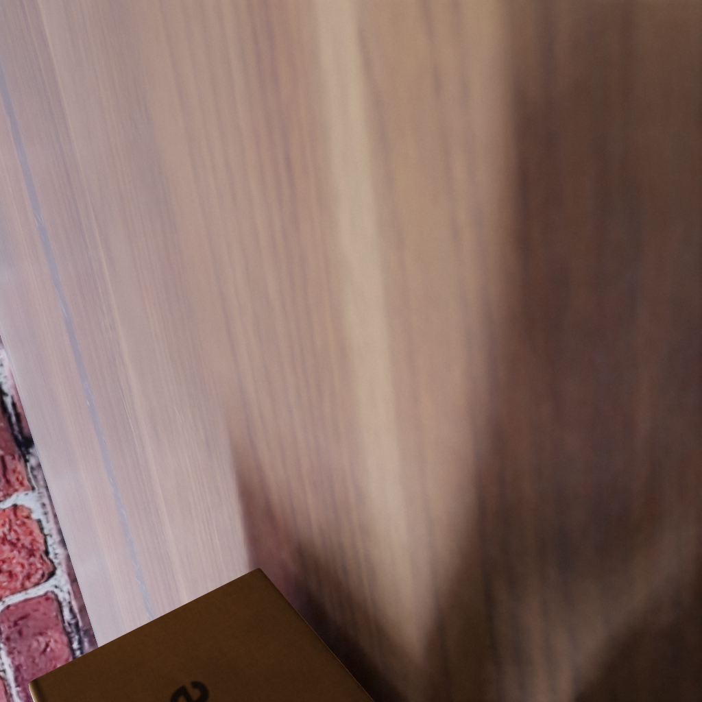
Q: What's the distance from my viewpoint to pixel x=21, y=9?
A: The depth is 26.4 cm.
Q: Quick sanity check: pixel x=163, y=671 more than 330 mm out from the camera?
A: no
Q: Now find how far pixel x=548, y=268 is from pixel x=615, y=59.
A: Approximately 2.8 cm.
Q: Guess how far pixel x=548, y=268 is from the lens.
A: Around 9.9 cm.
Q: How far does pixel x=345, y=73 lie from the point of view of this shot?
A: 12.2 cm from the camera.
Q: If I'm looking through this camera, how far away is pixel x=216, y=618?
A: It's about 20.0 cm away.
